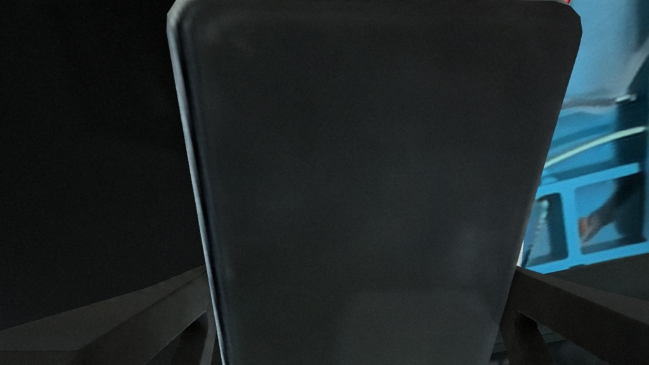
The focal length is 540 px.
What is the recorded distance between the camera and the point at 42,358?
0.227 feet

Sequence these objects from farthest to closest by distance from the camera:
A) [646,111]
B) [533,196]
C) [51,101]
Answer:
1. [646,111]
2. [51,101]
3. [533,196]

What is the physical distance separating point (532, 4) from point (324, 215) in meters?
0.060

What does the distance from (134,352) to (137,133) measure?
4.02 inches

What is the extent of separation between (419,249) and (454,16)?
56 mm

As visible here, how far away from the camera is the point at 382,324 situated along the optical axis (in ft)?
0.474

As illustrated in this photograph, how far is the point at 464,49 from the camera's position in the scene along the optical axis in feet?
0.326

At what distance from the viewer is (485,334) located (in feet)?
0.483

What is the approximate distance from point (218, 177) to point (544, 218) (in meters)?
0.165

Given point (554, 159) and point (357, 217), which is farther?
point (554, 159)

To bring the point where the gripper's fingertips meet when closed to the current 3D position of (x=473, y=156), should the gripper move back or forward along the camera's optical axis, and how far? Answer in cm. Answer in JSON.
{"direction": "back", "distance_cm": 3.4}

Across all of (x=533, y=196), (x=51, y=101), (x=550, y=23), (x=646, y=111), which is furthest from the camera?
(x=646, y=111)

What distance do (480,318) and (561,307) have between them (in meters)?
0.036

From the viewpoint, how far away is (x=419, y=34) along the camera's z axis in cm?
9.8

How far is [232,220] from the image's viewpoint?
123 millimetres

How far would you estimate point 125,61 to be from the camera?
162mm

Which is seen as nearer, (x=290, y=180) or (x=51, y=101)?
(x=290, y=180)

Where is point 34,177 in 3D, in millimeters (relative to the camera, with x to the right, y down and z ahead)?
(-100, -2, 185)

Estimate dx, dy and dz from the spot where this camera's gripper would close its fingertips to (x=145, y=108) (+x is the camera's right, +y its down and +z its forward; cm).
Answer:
(-6.6, -5.2, 2.3)

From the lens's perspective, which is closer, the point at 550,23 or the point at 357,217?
the point at 550,23

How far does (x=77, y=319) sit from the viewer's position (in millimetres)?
86

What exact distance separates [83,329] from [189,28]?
5.3cm

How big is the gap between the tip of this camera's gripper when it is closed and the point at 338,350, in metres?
0.020

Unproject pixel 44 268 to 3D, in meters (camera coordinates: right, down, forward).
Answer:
(-0.109, 0.034, 0.209)

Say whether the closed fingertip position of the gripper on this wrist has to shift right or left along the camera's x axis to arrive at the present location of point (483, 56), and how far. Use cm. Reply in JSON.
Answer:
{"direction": "right", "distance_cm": 2.0}

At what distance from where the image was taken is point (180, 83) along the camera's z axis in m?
0.103

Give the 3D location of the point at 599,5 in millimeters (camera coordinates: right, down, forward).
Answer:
(90, -58, 176)
